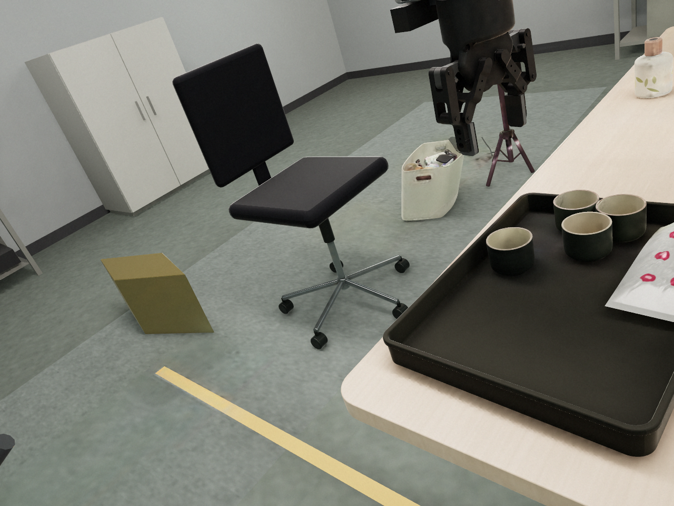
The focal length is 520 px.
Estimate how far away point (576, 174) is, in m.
0.86
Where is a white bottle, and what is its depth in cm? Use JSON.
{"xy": [655, 78], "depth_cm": 102.2}
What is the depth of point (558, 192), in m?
0.83
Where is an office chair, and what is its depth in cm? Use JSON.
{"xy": [315, 188], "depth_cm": 177.4}
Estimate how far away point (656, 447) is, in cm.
42.2
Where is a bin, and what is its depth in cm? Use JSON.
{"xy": [428, 181], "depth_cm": 233.2}
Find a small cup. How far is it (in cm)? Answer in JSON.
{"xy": [513, 246], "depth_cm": 69.5}
